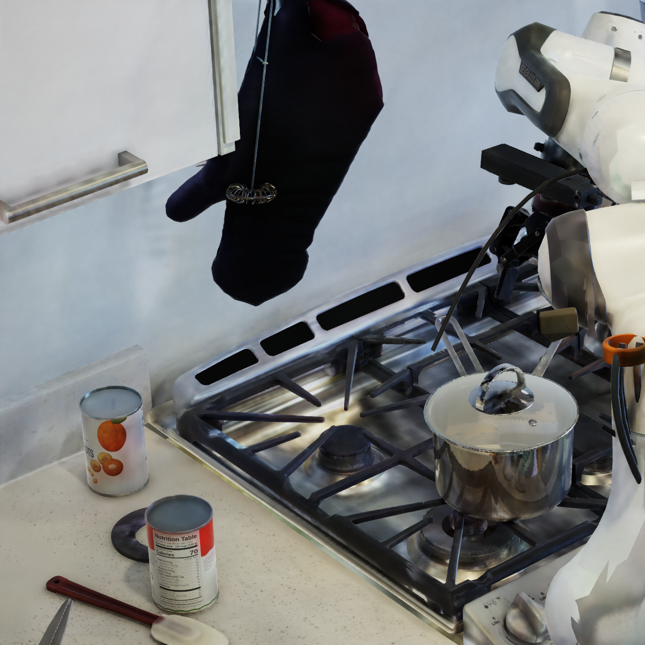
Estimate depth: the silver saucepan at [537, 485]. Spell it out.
Two hundred ninety centimetres.
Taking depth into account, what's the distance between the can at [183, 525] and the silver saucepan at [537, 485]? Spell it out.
Forty centimetres.
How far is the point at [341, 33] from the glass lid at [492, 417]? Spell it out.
Forty-seven centimetres.
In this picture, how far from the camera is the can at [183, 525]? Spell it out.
Two hundred eighty-three centimetres.
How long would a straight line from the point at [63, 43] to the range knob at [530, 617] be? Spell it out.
Eighty centimetres.
